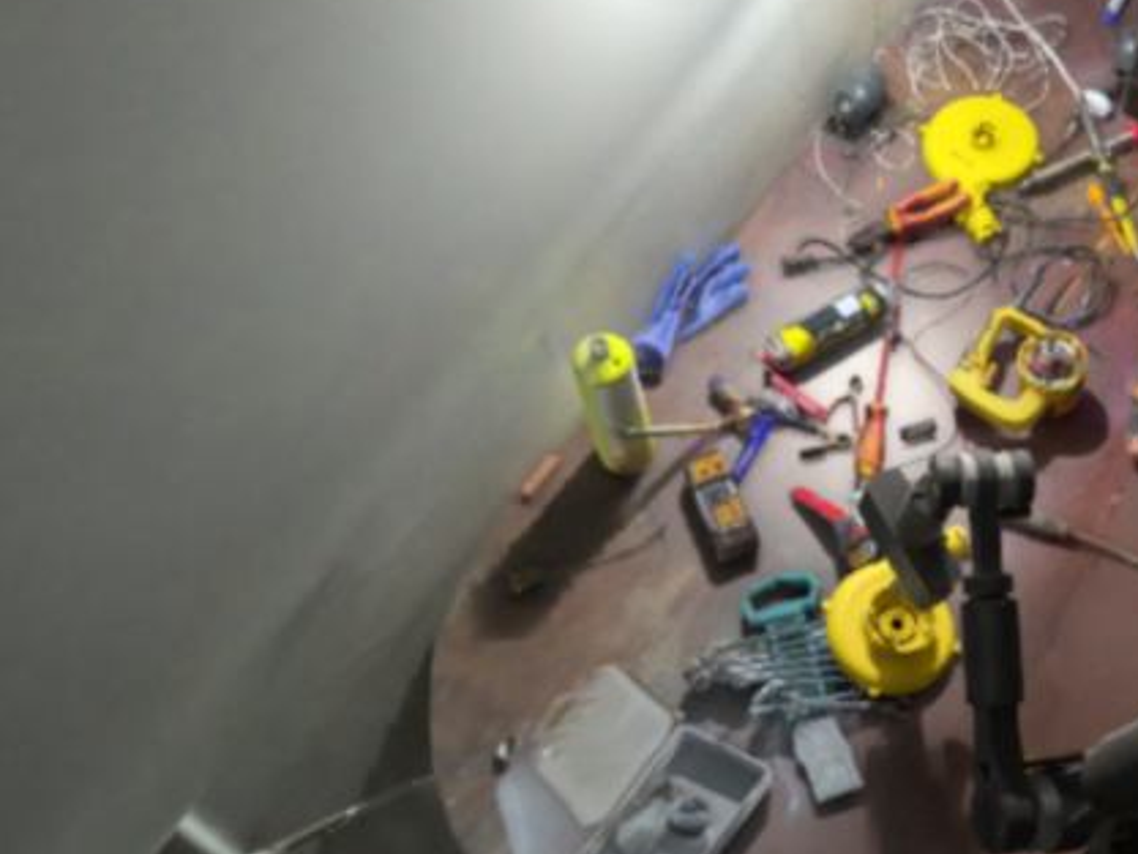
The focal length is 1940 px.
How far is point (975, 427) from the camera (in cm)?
244.8
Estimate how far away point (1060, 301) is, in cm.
252.8
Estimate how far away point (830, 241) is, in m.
2.593
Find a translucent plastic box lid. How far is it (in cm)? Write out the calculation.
Position in the image: (599, 765)
Endpoints: (540, 722), (717, 851)
Apparent span = sqrt((717 - 540)^2 + (851 - 722)^2) = 219 px
Physical span ≈ 26.5 cm
Depth = focal length * physical span / apparent span = 1940 * 26.5 / 219 = 234.7 cm
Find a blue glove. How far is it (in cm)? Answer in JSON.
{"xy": [678, 285], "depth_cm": 251.1}
